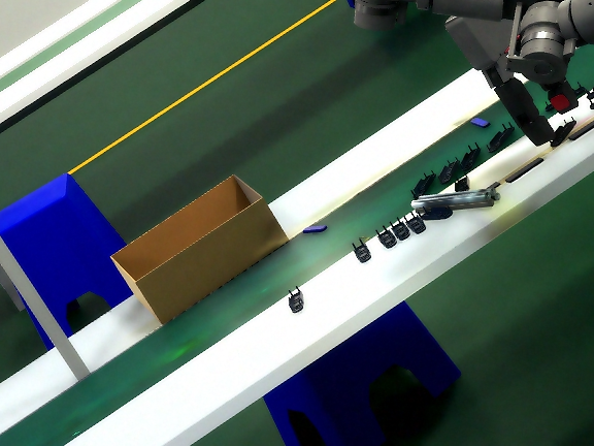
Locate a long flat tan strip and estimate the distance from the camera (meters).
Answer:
(526,167), 4.229 meters

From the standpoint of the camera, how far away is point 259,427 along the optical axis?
569.9cm

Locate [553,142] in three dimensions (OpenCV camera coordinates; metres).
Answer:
(0.489, -0.152, 4.270)

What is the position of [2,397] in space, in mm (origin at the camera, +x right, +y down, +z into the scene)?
(-621, 369, 4725)

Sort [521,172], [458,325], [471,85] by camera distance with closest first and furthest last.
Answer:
[521,172], [471,85], [458,325]

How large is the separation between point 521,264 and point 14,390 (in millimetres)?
1551

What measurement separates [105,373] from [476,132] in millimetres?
902

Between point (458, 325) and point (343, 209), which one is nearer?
point (343, 209)

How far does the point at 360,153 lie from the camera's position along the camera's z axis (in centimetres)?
487.9

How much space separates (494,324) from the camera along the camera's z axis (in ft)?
17.955

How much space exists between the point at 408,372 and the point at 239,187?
0.878 metres

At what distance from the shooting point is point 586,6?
3.795m

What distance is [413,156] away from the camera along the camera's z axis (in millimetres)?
4668

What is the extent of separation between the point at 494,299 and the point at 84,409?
1522 millimetres

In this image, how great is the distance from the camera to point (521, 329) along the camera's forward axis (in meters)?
5.360

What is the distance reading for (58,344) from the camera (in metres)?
4.530

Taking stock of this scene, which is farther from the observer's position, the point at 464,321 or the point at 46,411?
the point at 464,321

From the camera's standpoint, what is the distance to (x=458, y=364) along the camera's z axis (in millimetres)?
5378
